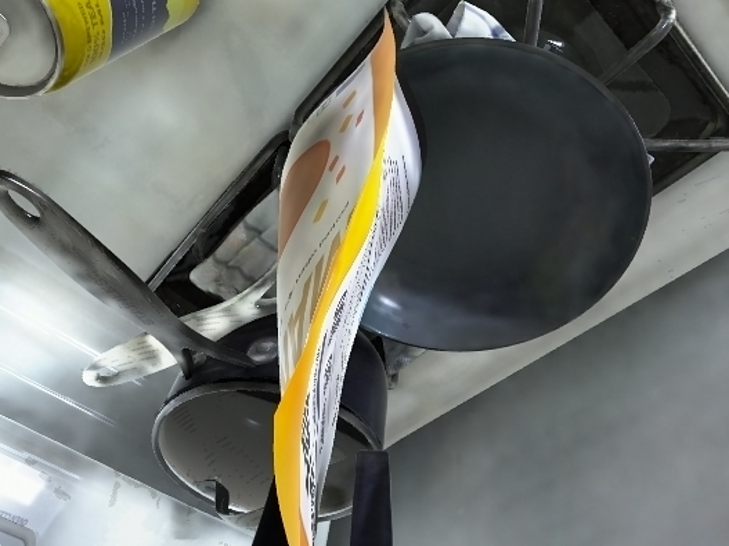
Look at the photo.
how far do I still have to push forward to be even with the stove grate at (198, 238)
roughly 11.4 inches
Does reaching the dark saucepan at (111, 277) mean moving the hand left or right?
left
does the gripper need to shift right to line up with the stove grate at (198, 238)
(Y/N)
N
